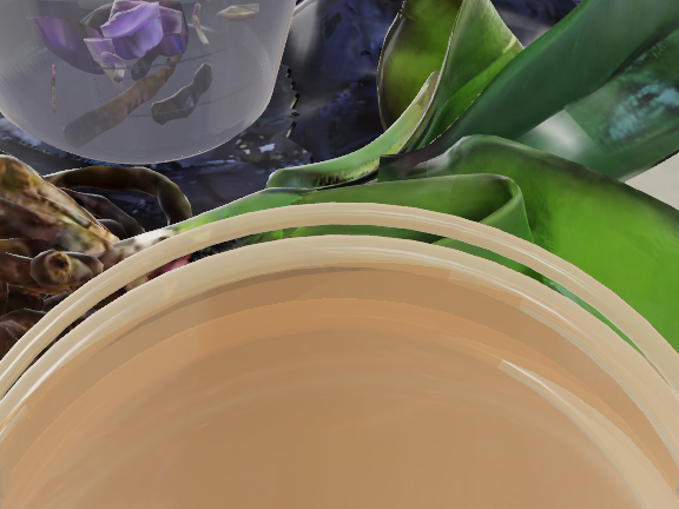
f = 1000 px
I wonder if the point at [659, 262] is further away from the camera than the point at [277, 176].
no

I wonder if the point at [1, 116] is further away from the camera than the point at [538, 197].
yes

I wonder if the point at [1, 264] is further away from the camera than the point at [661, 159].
no

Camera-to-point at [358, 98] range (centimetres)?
41.1cm

